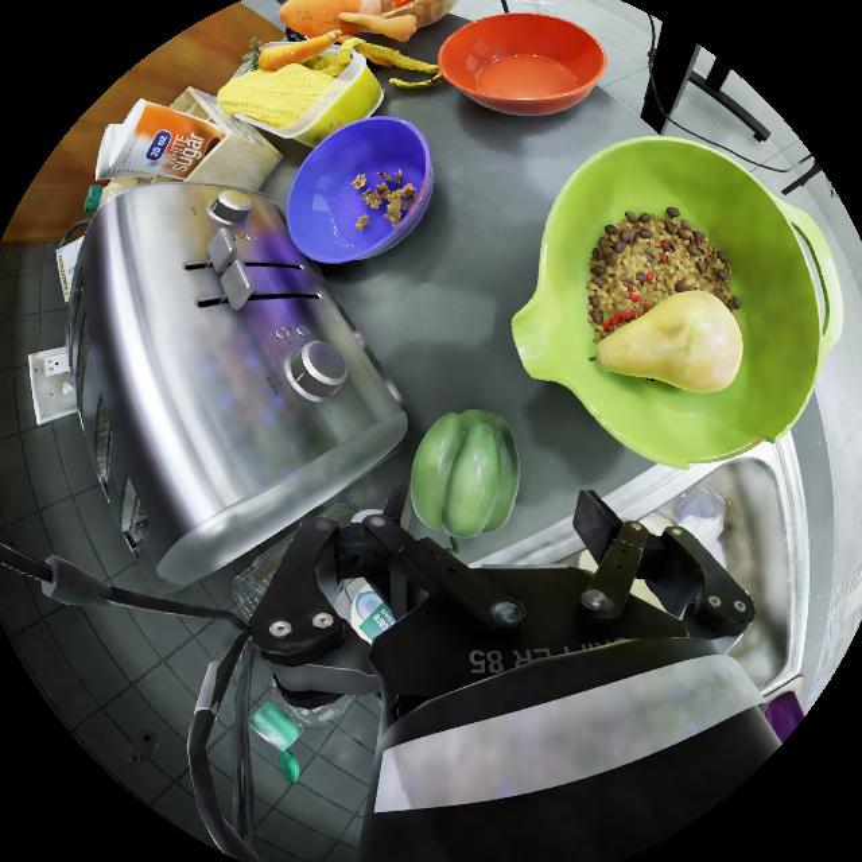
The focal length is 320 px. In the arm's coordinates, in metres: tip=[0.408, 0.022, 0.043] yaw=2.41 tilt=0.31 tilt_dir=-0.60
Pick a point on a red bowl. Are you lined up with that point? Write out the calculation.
Red bowl: at (476, 66)
Spot straight below the gripper: (504, 467)
Gap right in the picture ~ -0.043 m
Gap up in the picture ~ 0.363 m
Picture right, in the arm's axes = (cos(yaw), sin(yaw)) = (cos(2.41), sin(2.41)) = (-0.744, 0.668)
Picture up, in the arm's axes = (-sin(yaw), cos(yaw)) = (-0.668, -0.744)
Move = gap right * picture right + gap up * picture up = -0.043 * (-0.744, 0.668) + 0.363 * (-0.668, -0.744) = (-0.210, -0.299) m
Goal = tip + move = (0.408, 0.022) + (-0.210, -0.299) = (0.198, -0.277) m
Distance to move = sqrt((-0.210)**2 + (-0.299)**2) = 0.365 m
Lined up (within 0.02 m)? 0.365 >= 0.02, so no
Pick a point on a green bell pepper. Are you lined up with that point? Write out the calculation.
Green bell pepper: at (470, 455)
Spot straight below the gripper: (504, 467)
Gap right in the picture ~ -0.019 m
Gap up in the picture ~ 0.010 m
Picture right, in the arm's axes = (cos(yaw), sin(yaw)) = (cos(2.41), sin(2.41)) = (-0.744, 0.668)
Picture up, in the arm's axes = (-sin(yaw), cos(yaw)) = (-0.668, -0.744)
Move = gap right * picture right + gap up * picture up = -0.019 * (-0.744, 0.668) + 0.010 * (-0.668, -0.744) = (0.007, -0.020) m
Goal = tip + move = (0.408, 0.022) + (0.007, -0.020) = (0.415, 0.002) m
Distance to move = sqrt(0.007**2 + (-0.020)**2) = 0.021 m
Lined up (within 0.02 m)? 0.021 >= 0.02, so no
